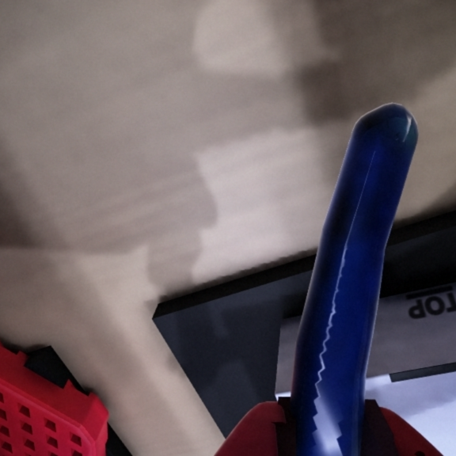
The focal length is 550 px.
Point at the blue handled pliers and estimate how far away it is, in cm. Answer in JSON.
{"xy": [336, 320], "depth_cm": 8.9}
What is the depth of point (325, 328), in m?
0.090
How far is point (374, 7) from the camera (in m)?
0.141
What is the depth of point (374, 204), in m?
0.079
